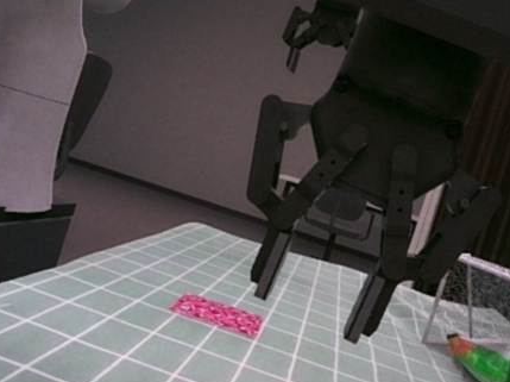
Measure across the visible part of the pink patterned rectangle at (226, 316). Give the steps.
Real span ≈ 8.6 cm
Endpoints: (177, 300), (260, 327)
Apparent span = sqrt((260 - 177)^2 + (327 - 300)^2) = 87 px
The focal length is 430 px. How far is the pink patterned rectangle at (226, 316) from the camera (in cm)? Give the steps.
Distance = focal length * real span / apparent span = 430 * 8.6 / 87 = 42.5 cm
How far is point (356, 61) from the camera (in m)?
0.217
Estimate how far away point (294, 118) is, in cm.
23.9
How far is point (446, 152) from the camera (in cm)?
22.4
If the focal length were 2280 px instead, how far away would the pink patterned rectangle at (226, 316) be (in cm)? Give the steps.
Distance = focal length * real span / apparent span = 2280 * 8.6 / 87 = 225.4 cm
